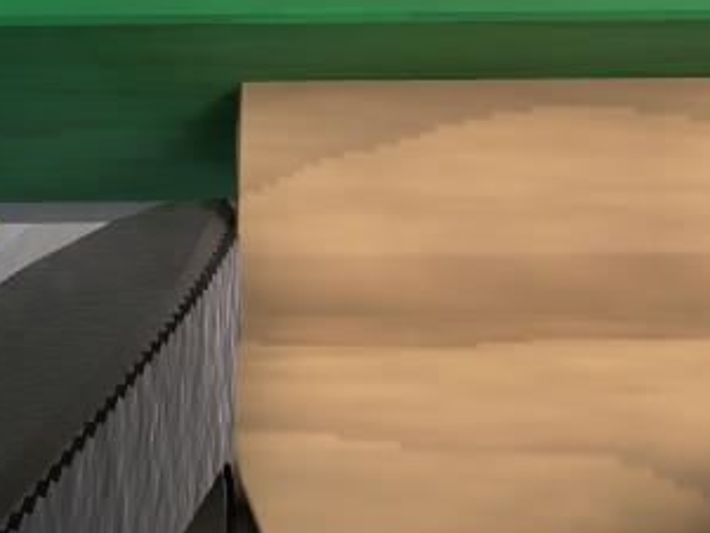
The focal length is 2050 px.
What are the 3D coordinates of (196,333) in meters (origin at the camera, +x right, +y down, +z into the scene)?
(-0.006, 0.002, 0.076)

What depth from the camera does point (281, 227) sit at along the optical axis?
8.8 cm

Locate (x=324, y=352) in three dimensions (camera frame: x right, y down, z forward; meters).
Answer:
(-0.001, 0.004, 0.087)

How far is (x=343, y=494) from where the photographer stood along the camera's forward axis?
0.09 metres

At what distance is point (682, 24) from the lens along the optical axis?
0.08 meters

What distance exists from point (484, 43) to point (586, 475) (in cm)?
1.8

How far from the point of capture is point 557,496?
0.09 meters

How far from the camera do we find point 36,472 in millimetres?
56

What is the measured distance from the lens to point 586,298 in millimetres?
88

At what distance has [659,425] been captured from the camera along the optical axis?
8.5cm

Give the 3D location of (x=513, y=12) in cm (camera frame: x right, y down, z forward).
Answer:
(0.6, -1.0, 8.1)

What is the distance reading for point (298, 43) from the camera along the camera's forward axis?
8.4 cm

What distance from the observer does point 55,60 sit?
87mm
